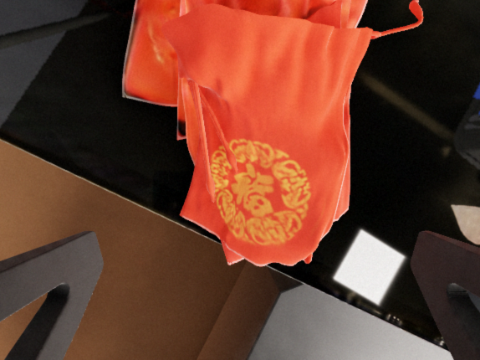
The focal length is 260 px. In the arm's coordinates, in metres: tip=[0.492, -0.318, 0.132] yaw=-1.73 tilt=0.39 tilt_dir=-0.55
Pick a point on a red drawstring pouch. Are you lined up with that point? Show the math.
Red drawstring pouch: at (303, 155)
Going straight down, the gripper lands at: (234, 201)
Offset right in the image ≈ 0.033 m
Offset up in the image ≈ 0.029 m
Image right, in the arm's axes = (cos(yaw), sin(yaw)) = (cos(-1.73), sin(-1.73)) = (-0.159, -0.987)
Image up, in the arm's axes = (-sin(yaw), cos(yaw)) = (0.987, -0.159)
Move = offset right × image right + offset up × image up = 0.033 × (-0.159, -0.987) + 0.029 × (0.987, -0.159) = (0.023, -0.037) m
Target = tip + move = (0.492, -0.318) + (0.023, -0.037) = (0.515, -0.355) m
Length of the move = √(0.023² + (-0.037)²) = 0.044 m
Lined up (within 0.02 m)? 0.044 ≥ 0.02, so no
